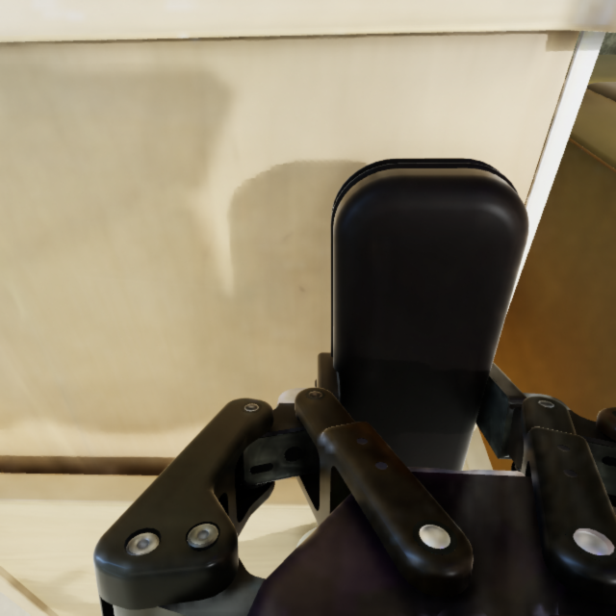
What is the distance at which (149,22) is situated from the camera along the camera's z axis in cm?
13.6

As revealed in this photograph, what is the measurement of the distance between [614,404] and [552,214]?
0.164m

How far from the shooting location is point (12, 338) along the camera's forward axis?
233 millimetres

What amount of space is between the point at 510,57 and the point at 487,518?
0.146 metres

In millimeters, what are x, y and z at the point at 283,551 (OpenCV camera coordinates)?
(-18, 177, 303)

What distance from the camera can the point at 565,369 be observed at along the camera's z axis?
336 mm

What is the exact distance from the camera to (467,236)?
0.365ft

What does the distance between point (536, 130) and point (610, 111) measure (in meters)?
0.325

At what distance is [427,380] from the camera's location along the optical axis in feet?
0.452

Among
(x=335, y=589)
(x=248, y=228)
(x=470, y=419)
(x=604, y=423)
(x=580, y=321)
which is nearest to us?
(x=335, y=589)

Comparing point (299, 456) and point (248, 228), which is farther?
point (248, 228)

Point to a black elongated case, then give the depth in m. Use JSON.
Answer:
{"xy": [439, 260], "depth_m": 0.115}

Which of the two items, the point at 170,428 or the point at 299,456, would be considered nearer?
the point at 299,456

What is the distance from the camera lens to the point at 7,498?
0.888 ft

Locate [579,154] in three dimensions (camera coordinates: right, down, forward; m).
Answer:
(0.209, -0.118, 0.319)

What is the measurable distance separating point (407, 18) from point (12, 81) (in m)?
0.142

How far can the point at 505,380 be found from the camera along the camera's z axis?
0.451ft

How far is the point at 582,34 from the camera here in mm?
139
